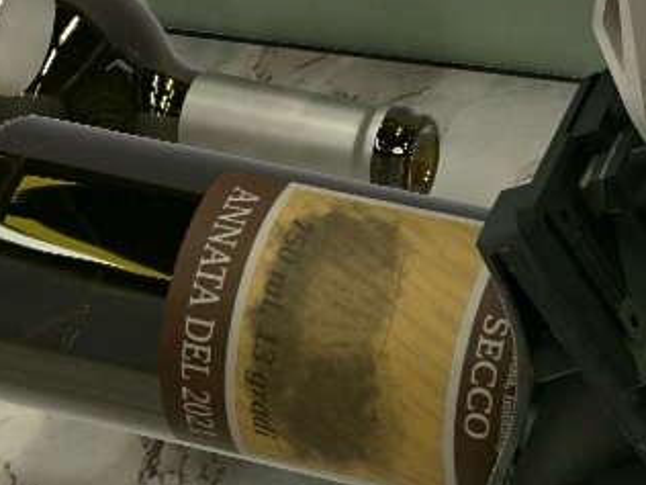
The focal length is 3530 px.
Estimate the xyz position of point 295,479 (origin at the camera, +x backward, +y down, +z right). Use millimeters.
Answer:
(-934, 63, -7)

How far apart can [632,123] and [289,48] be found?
32.7 cm

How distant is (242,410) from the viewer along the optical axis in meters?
0.863

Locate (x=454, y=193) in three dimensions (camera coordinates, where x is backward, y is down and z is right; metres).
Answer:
(-1.029, -0.014, 0.038)

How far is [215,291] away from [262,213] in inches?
0.90

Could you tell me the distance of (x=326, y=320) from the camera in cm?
84.8

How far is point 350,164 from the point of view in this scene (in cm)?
96.7

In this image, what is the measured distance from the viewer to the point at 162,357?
0.865 m

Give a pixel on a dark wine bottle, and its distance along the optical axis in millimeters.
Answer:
[422,363], 839 millimeters

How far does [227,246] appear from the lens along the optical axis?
33.90 inches

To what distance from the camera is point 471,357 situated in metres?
0.835

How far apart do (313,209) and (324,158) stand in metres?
0.107

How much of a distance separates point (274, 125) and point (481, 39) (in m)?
0.113

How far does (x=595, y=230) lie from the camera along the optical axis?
0.782 metres

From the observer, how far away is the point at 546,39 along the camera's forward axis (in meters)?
1.056
